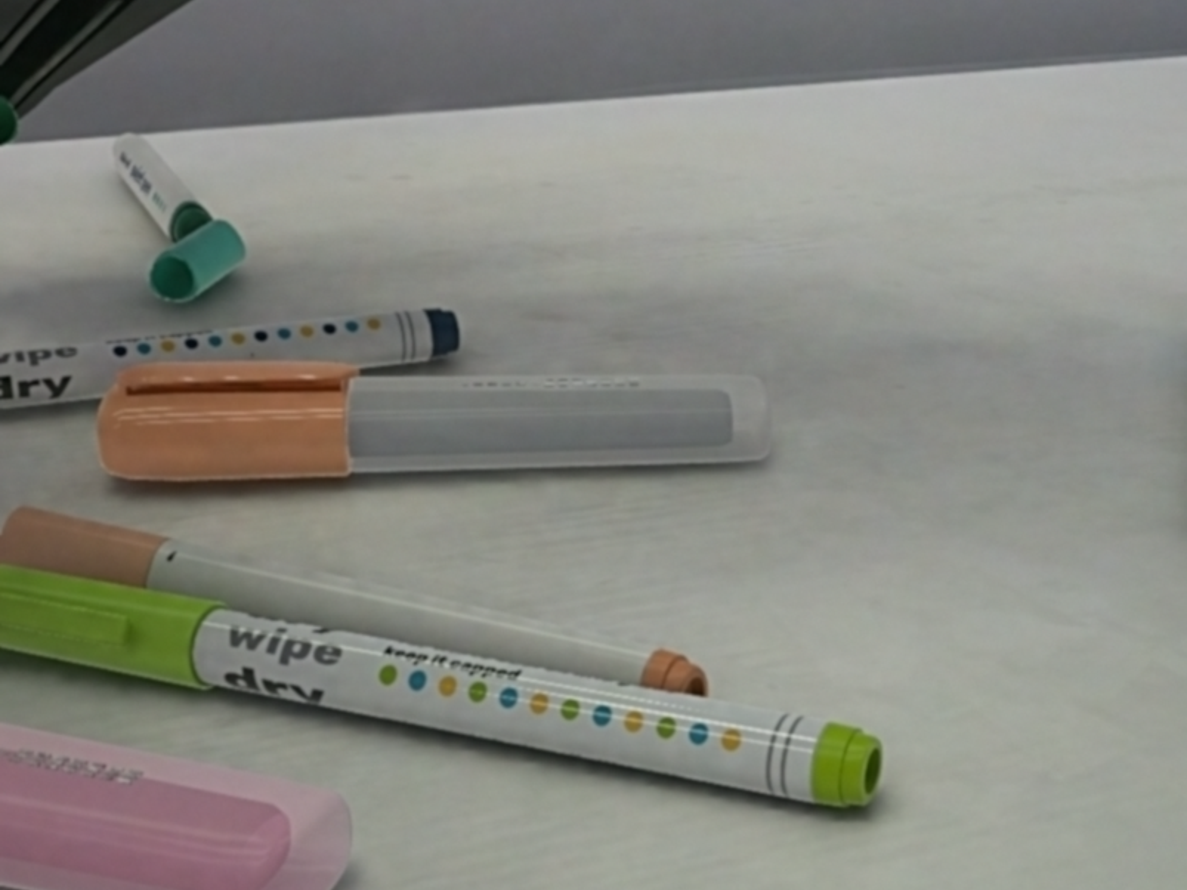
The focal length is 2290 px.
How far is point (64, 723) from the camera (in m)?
0.325
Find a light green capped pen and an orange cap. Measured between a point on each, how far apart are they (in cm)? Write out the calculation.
Light green capped pen: pixel (649, 717), depth ≈ 30.4 cm
Orange cap: pixel (226, 398), depth ≈ 41.0 cm
Offset in the image plane ≈ 9.6 cm
Depth offset = 41.0 − 30.4 = 10.6 cm
Total distance = √(offset in the image plane² + depth offset²) = √(9.6² + 10.6²) = 14.3 cm
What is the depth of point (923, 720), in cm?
32.6
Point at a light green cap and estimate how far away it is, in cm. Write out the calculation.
Location: (74, 609)
Edge pixels: (101, 666), (115, 584)
Apparent span = √((115 − 101)² + (666 − 584)²) = 83 px
True span ≈ 1.2 cm
Depth = focal length × true span / apparent span = 2290 × 1.2 / 83 = 33.1 cm
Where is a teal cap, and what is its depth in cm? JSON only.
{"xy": [195, 256], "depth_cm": 52.7}
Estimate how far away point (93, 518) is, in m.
0.401
